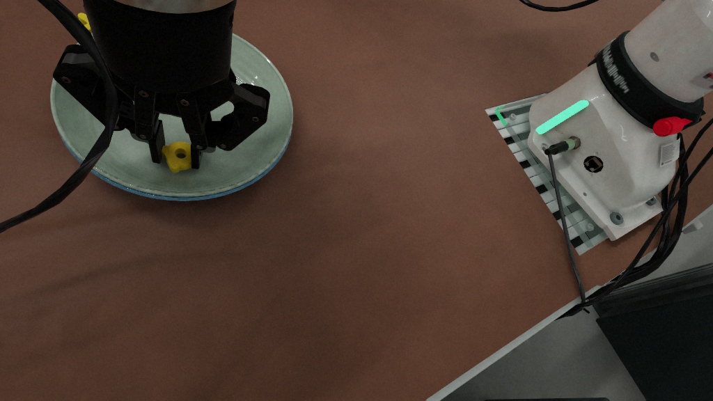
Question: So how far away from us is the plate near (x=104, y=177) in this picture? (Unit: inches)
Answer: 11.8 inches.

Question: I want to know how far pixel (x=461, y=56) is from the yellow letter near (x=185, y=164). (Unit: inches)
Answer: 17.3 inches.

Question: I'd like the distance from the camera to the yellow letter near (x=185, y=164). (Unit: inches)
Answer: 13.4 inches.

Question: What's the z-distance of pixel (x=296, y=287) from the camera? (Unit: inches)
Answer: 13.8 inches.

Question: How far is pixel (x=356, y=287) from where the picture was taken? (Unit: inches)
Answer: 14.5 inches.

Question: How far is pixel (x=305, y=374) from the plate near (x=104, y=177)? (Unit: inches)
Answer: 8.8 inches.

